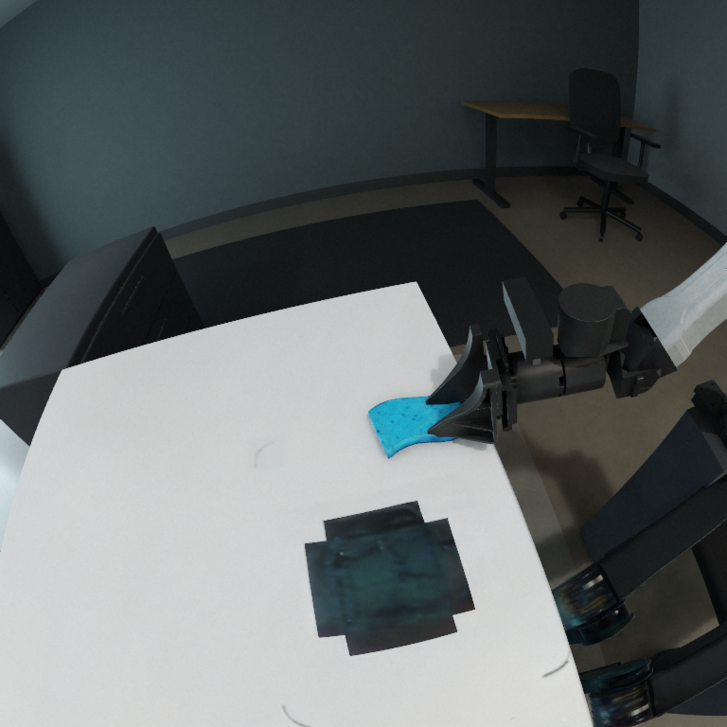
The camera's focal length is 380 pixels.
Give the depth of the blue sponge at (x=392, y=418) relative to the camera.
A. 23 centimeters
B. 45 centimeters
B
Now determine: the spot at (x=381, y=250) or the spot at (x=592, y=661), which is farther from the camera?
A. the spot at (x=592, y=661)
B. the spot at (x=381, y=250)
B
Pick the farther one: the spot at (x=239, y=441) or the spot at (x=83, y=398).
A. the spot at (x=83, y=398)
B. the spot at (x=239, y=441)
A
